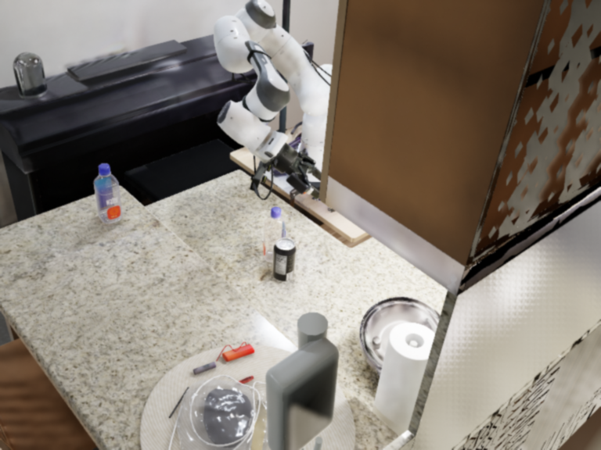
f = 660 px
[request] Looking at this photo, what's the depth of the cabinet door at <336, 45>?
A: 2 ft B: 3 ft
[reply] B
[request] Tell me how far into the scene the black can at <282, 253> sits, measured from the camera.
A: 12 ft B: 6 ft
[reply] B
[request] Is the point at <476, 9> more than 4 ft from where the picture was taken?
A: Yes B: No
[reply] B
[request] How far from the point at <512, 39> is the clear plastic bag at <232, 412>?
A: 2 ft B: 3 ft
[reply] B
